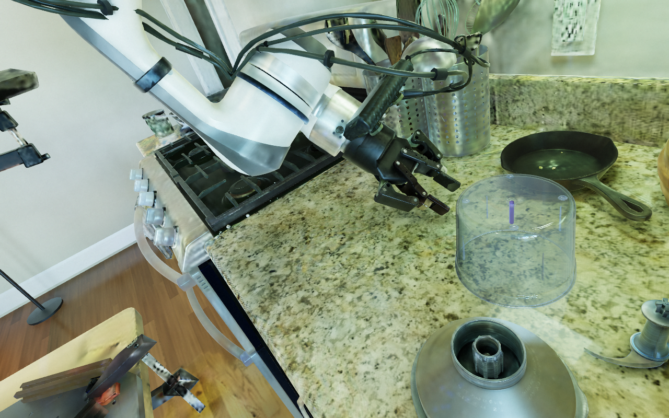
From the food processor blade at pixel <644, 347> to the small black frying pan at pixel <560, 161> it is 35.1 centimeters.
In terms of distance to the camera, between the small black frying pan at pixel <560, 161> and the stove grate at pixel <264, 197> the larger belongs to the stove grate.
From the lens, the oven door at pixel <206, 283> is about 72.8 centimeters away.
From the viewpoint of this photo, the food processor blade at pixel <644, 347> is 30.6 centimeters away.
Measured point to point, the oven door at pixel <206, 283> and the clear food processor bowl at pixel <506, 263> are 59.1 centimeters apart.
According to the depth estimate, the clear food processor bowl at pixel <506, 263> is 36.2 centimeters from the camera.
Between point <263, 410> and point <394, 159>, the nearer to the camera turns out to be point <394, 159>.
